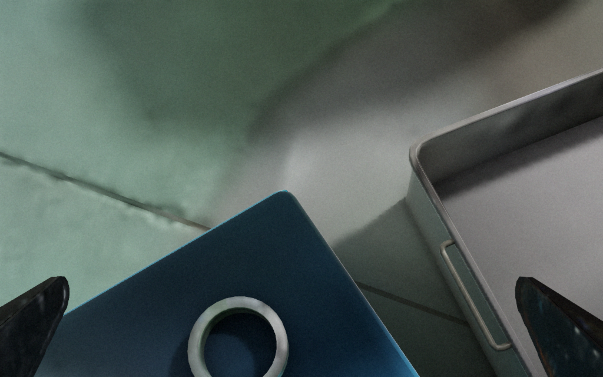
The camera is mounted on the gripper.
- left/right + up/down from the tool axis to the metal ring at x=241, y=302
Tell me briefly.
- 3.0 cm left and 10.5 cm down.
- vertical offset of point x=205, y=266 from the tool axis in the gripper's frame? Tell me briefly.
- Point x=205, y=266 is 10.2 cm down.
- Quick one: in the hand's frame, is point x=278, y=356 up or down from the tool line, and how far? Tell me briefly.
- Offset is 12.4 cm down.
- How much should the hand move in the plane at right angles to the fingers to point right at point x=73, y=318? Tell me briefly.
- Just 12.9 cm left and 12.3 cm down.
- How far does point x=278, y=356 sit to either side of the jaws? Tell me briefly.
- Best guess: 1.0 cm left.
- How far must the end effector move forward until its tips are level with the metal ring at x=241, y=302? Tell me briefly.
- 12.5 cm more.
- Align with point x=205, y=266: left or right? Tell me briefly.
- Hmm, left.
